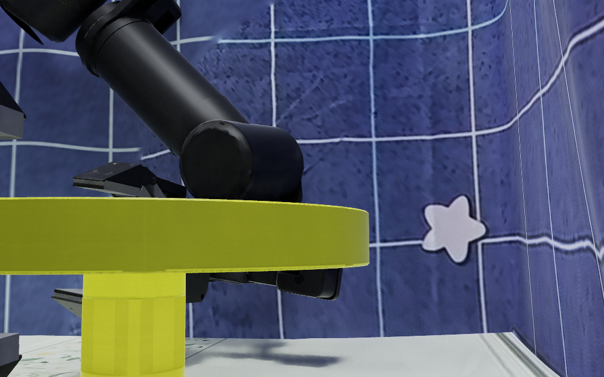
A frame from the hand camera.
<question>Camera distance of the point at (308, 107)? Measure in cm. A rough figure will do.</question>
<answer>71 centimetres</answer>
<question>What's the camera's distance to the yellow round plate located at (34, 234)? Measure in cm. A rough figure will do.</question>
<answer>18 centimetres</answer>
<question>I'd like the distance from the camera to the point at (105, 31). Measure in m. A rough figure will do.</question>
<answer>0.64 metres</answer>
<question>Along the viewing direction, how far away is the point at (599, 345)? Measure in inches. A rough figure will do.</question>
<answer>15 inches</answer>
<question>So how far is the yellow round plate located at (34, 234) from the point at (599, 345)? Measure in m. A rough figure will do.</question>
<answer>0.34 metres</answer>
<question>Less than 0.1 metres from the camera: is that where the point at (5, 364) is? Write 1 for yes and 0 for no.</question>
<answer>0</answer>
